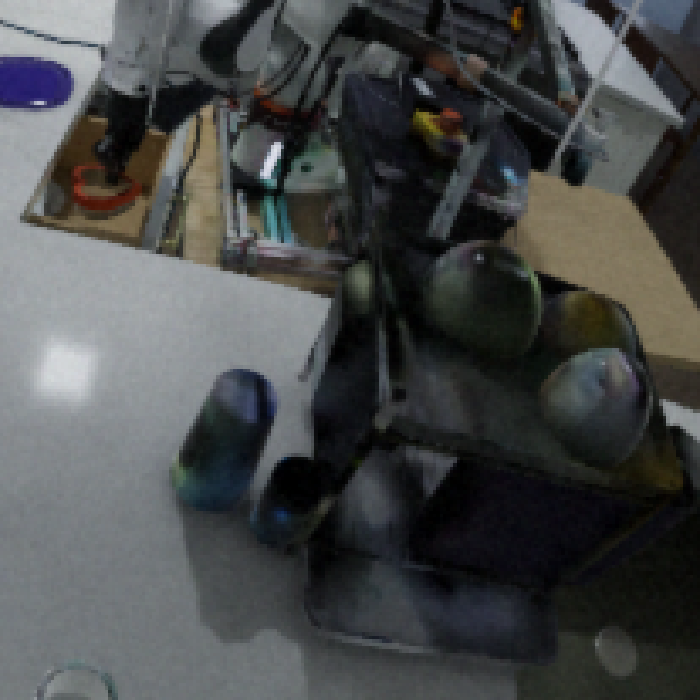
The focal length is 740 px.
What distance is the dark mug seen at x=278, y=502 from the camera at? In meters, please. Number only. 0.632
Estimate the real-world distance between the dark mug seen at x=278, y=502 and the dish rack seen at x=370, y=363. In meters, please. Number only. 0.144
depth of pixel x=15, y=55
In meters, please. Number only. 1.134
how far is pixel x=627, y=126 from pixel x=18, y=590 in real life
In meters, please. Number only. 2.308
